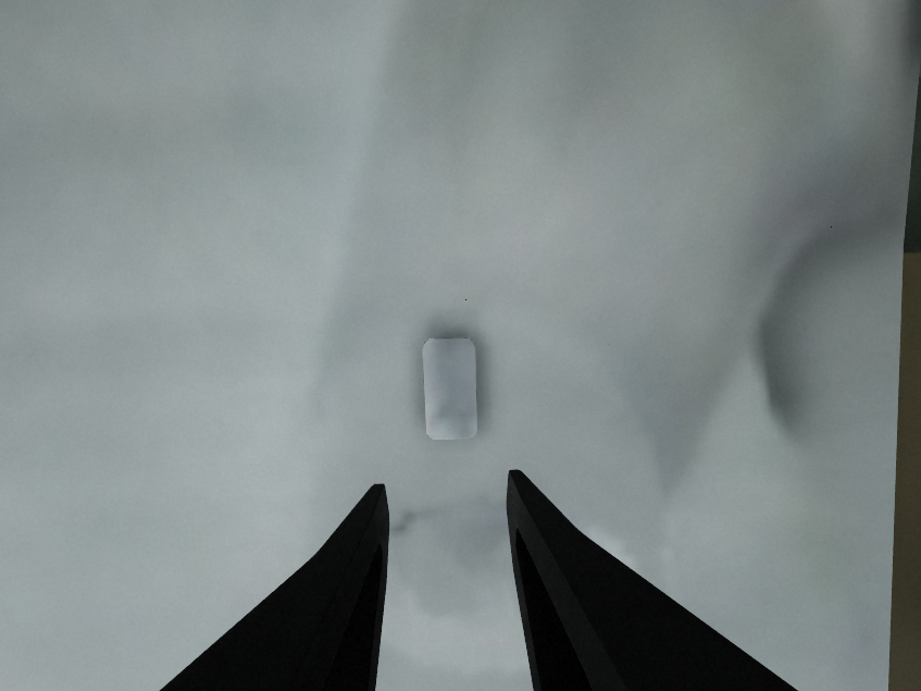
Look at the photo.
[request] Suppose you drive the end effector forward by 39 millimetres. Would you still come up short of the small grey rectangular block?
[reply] yes
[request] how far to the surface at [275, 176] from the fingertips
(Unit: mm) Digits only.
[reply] 125
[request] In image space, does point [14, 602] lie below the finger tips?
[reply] yes
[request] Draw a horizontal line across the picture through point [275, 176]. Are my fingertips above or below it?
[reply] below
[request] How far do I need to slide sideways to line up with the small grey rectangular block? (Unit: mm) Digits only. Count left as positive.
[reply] -3
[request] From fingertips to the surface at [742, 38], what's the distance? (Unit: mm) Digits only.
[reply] 185
